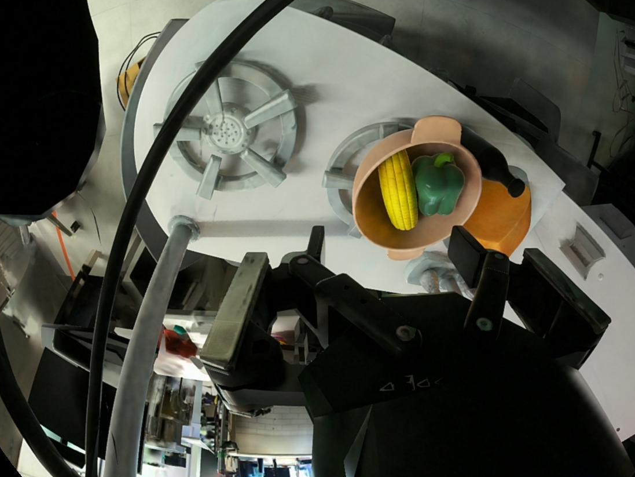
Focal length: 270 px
Report the depth value at the green toy pepper near [427, 175]. [inches] Round it. Tell me briefly. From the viewpoint of this photo, the green toy pepper near [427, 175] is 8 inches away.
Report the depth value at the yellow toy corn near [389, 178]. [inches] Round it. Tell me briefly. From the viewpoint of this photo, the yellow toy corn near [389, 178] is 9 inches away.
Report the depth value at pixel [565, 228]. [inches] Round it. Tell me briefly. From the viewpoint of this photo, pixel [565, 228] is 12 inches away.
Report the depth value at pixel [93, 193]. [inches] Round it. Tell me briefly. From the viewpoint of this photo, pixel [93, 193] is 47 inches away.
Report the depth value at pixel [455, 125]. [inches] Round it. Tell me briefly. From the viewpoint of this photo, pixel [455, 125] is 7 inches away.
Report the depth value at pixel [257, 372]. [inches] Round it. Tell me briefly. From the viewpoint of this photo, pixel [257, 372] is 3 inches away.
